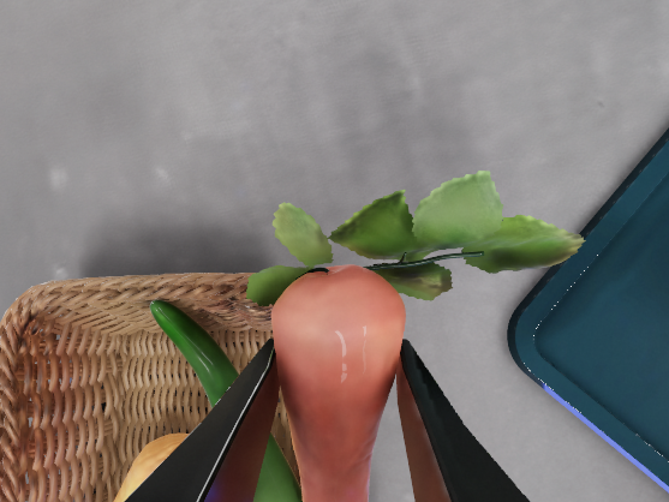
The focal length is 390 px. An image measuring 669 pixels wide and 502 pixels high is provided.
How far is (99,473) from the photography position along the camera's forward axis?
248mm

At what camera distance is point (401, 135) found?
262 mm

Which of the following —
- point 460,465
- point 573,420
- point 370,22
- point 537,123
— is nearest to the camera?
point 460,465

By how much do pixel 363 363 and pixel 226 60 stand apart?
261mm

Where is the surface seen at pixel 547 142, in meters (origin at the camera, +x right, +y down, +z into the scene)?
(0.136, -0.069, 0.246)

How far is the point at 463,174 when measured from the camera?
0.25 m

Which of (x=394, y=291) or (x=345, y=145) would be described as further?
(x=345, y=145)

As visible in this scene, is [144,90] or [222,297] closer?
[222,297]

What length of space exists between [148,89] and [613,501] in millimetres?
405

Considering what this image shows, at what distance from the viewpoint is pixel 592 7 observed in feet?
0.82

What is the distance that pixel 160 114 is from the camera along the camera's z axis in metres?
0.29

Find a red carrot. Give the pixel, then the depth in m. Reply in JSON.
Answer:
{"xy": [347, 304], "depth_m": 0.106}

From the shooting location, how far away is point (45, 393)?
0.751ft

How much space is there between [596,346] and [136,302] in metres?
0.26

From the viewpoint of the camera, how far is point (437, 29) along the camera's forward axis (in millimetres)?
265

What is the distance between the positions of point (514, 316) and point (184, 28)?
305mm

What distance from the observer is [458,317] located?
0.798 ft

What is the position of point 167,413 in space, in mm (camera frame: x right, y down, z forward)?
(-106, 104, 253)
